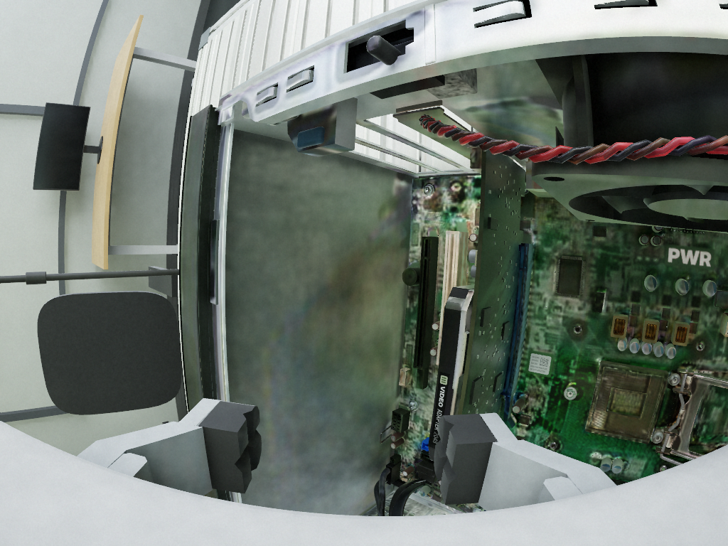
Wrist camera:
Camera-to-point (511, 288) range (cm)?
18.2 centimeters
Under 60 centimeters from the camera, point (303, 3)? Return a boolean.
true
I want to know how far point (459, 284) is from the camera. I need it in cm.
21.4 centimeters
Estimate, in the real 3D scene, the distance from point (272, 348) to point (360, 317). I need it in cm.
6.7 centimeters
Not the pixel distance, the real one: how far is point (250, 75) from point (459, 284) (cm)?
40.2 centimeters
